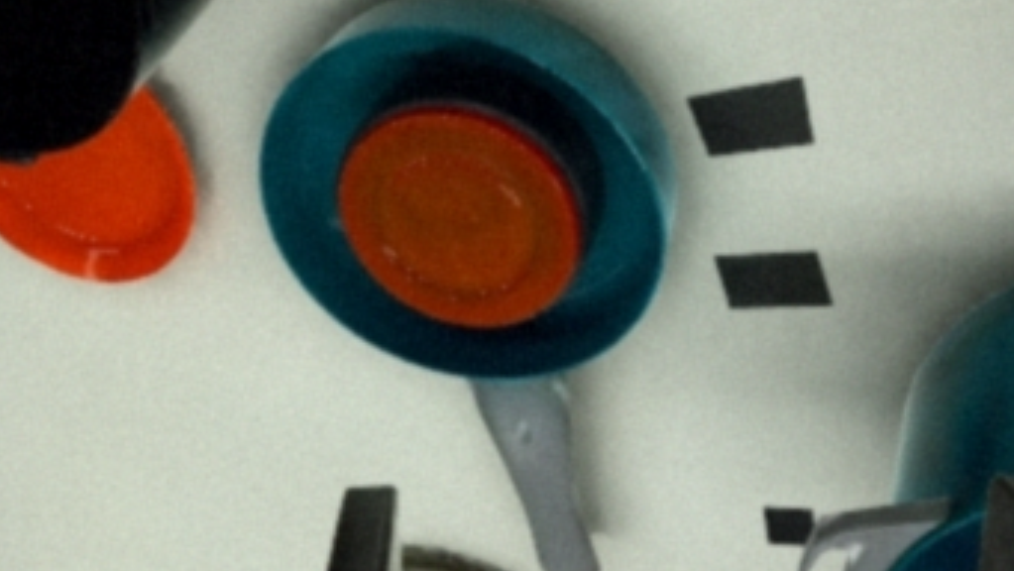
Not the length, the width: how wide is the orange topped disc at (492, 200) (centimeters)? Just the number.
7.0
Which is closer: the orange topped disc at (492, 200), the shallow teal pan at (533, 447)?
orange topped disc
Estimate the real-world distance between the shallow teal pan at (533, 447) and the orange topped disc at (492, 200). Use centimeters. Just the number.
9.2
